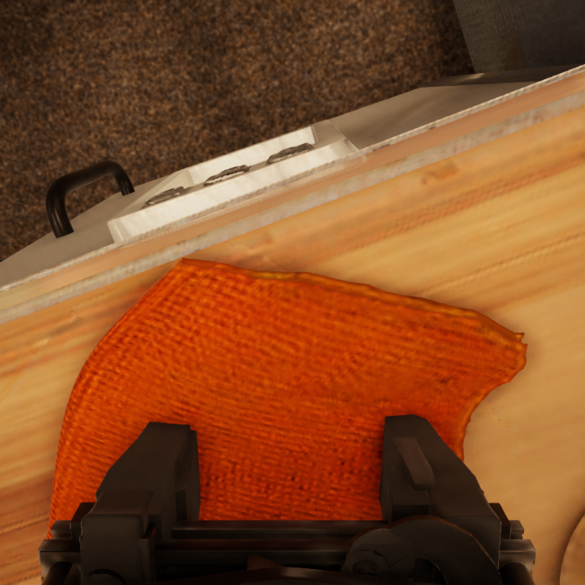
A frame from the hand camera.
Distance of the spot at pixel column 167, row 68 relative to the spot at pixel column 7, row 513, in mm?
~547 mm
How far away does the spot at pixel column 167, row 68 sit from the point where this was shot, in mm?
~654 mm
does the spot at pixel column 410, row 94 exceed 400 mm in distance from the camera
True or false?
true
